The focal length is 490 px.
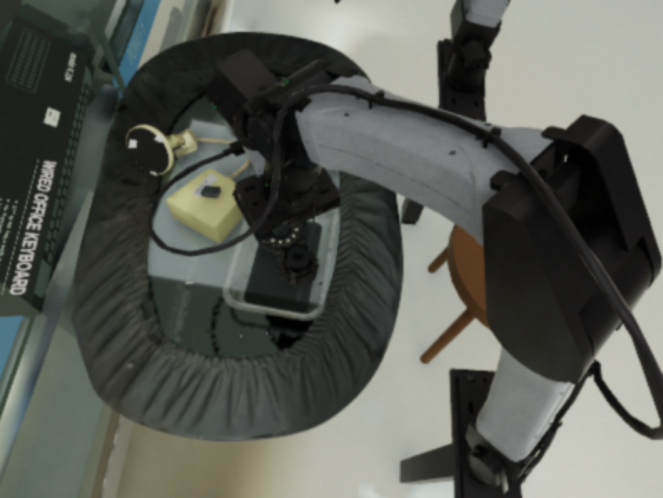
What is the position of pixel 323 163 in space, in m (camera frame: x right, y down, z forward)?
(-0.006, -0.065, 0.379)

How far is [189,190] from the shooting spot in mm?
691

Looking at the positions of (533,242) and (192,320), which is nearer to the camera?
(533,242)

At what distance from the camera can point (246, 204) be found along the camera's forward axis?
1.782 feet

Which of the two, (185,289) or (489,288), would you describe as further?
(185,289)

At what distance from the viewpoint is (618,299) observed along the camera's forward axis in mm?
190

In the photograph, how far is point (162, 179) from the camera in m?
0.77

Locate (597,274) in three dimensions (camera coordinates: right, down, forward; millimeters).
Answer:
(108, 10, 193)

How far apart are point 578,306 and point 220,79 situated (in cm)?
36.4

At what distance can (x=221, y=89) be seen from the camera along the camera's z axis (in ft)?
1.53

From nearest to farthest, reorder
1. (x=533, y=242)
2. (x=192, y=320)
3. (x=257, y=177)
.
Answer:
(x=533, y=242) → (x=257, y=177) → (x=192, y=320)

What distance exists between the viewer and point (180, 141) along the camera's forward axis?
0.76m

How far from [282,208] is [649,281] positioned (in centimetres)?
35.7

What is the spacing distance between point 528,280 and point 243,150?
1.343 ft

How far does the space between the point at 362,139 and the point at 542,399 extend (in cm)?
22.9

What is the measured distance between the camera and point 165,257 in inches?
27.83

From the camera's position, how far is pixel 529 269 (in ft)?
0.79

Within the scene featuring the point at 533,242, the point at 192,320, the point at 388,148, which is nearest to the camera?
the point at 533,242

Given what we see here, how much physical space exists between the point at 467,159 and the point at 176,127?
2.121 ft

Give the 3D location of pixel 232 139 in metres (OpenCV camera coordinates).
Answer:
(-0.159, -0.178, 0.808)

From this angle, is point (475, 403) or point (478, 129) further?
point (475, 403)

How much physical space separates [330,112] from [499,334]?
0.19 m

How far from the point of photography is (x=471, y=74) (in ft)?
2.67
